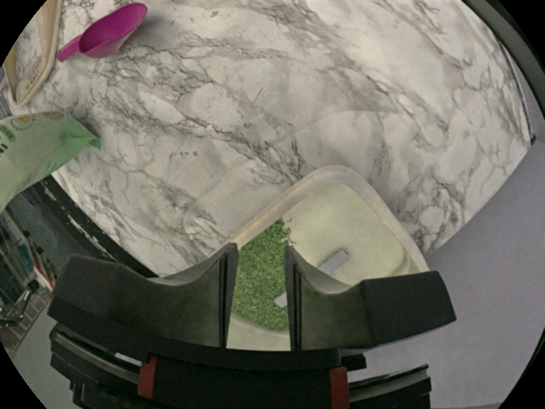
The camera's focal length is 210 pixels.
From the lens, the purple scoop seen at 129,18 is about 130 mm away.
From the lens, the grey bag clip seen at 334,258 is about 280 mm away.
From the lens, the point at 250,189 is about 254 mm away.
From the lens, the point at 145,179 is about 260 mm away.
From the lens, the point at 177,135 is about 226 mm away.
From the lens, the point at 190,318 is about 63 mm away.
